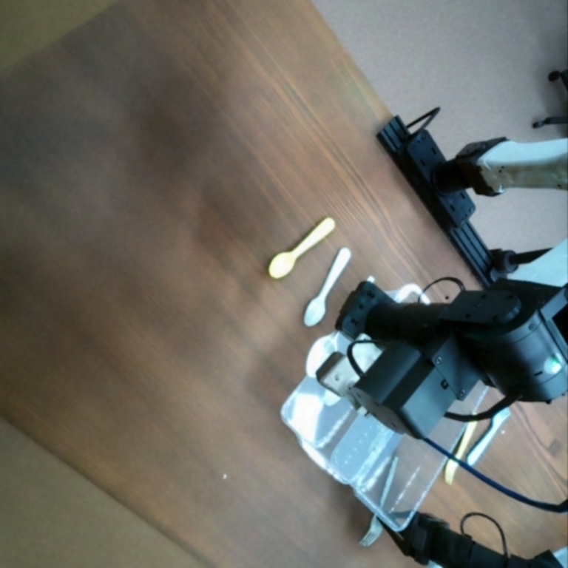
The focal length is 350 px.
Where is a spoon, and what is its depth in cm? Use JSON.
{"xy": [317, 313], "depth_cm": 61.5}
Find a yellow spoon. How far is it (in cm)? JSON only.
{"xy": [277, 265], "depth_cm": 59.7}
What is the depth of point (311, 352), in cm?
48.9
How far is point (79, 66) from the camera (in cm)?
49.1
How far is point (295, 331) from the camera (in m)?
0.611
